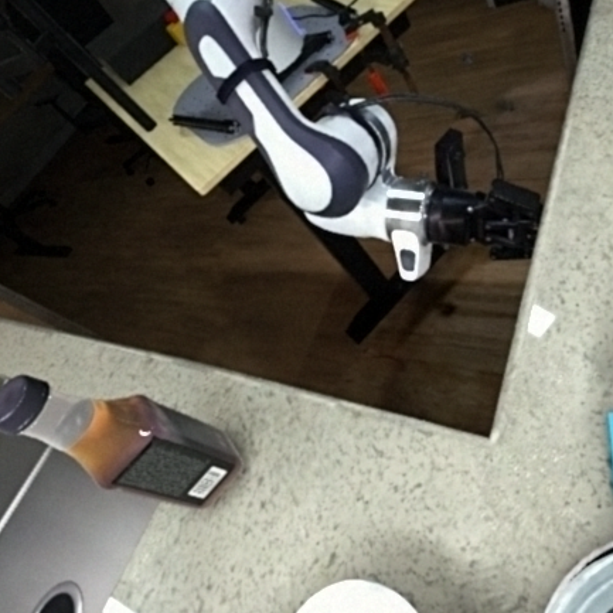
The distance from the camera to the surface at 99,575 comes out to 77.8 centimeters.
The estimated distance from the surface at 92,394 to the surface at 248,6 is 54.7 centimeters.
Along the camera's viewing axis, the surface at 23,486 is 99.3 centimeters out.
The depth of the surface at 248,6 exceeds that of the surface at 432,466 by 10.1 centimeters.
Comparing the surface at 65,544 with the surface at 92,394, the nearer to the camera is the surface at 92,394.
